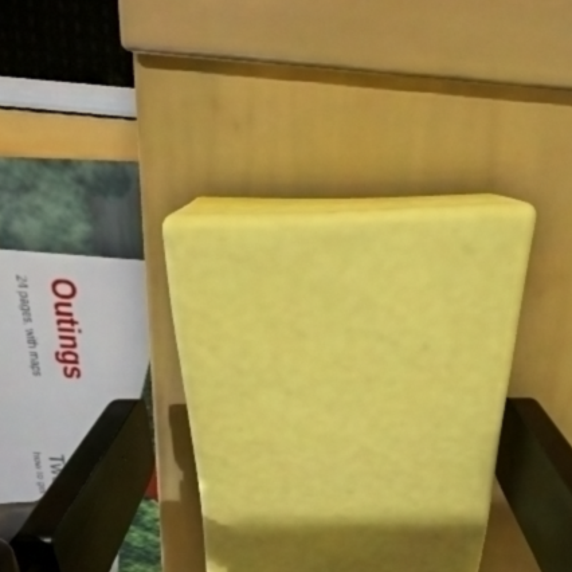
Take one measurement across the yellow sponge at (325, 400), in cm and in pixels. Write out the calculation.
Actual size ≈ 6.4 cm
Opposite edges: (186, 400), (506, 400)
Size in pixels = 506 - 186 = 320 px
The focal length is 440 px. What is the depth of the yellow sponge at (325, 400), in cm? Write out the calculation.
Distance = focal length · actual size / size in pixels = 440 · 6.4 / 320 = 8.8 cm
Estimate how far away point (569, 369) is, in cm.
11.4
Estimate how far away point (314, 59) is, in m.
0.086
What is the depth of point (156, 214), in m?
0.101
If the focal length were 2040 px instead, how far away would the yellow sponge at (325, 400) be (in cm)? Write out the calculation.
Distance = focal length · actual size / size in pixels = 2040 · 6.4 / 320 = 40.8 cm
